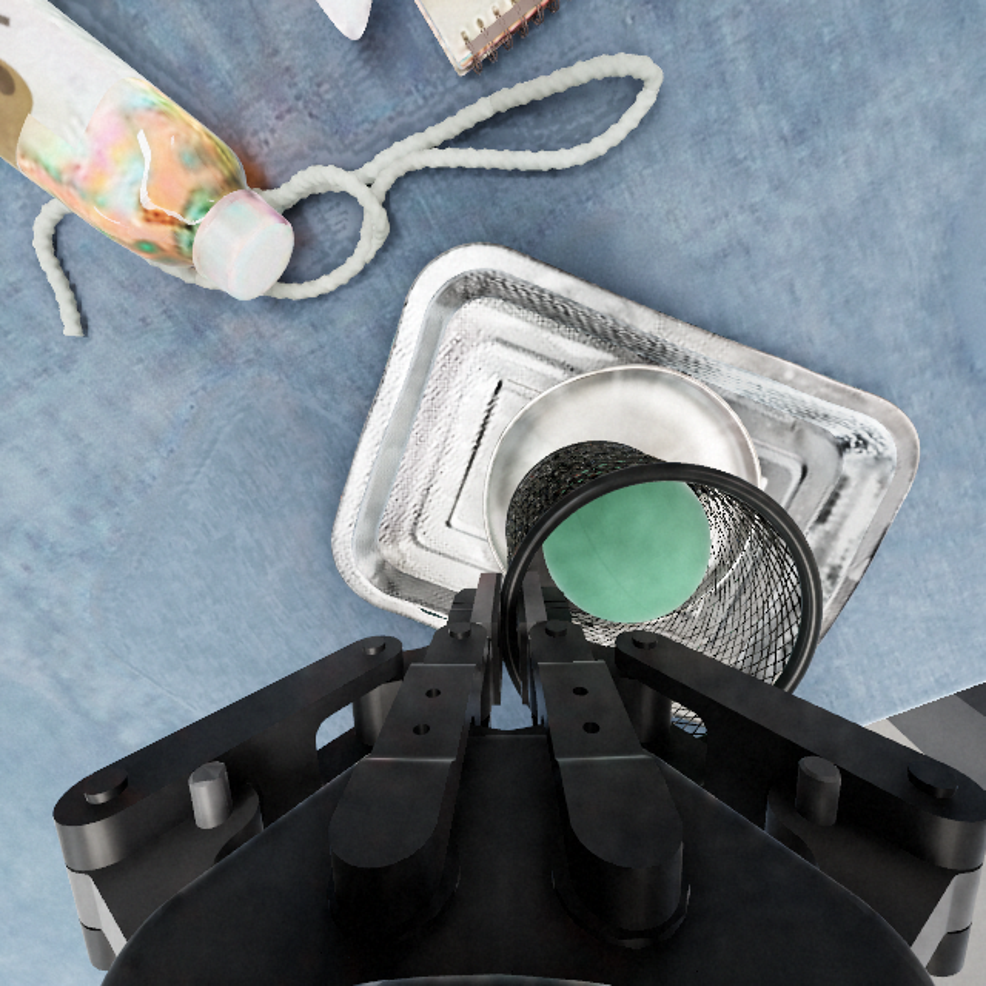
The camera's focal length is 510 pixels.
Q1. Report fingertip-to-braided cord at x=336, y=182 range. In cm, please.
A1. That's about 19.4 centimeters.

